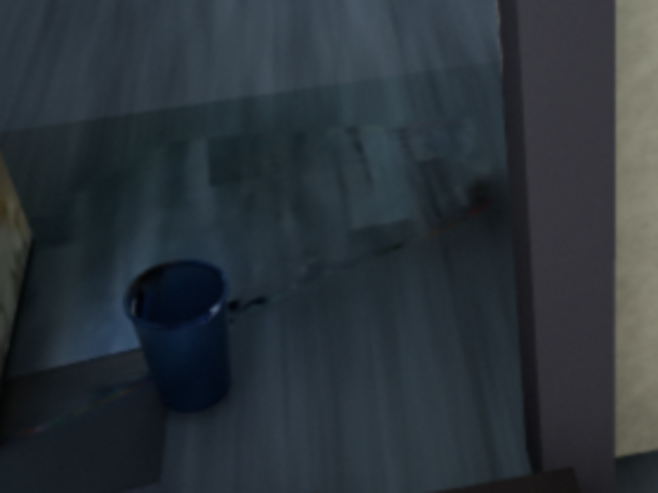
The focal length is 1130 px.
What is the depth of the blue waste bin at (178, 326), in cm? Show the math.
Real size ≈ 24.1 cm
Opposite edges: (174, 260), (181, 412)
Size in the image = √((181 − 174)² + (412 − 260)²) = 152 px
Distance from the camera = focal length × real size ÷ size in the image = 1130 × 24.1 ÷ 152 = 179.2 cm
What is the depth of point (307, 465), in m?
1.700
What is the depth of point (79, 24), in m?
2.919
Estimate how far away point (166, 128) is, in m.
2.489
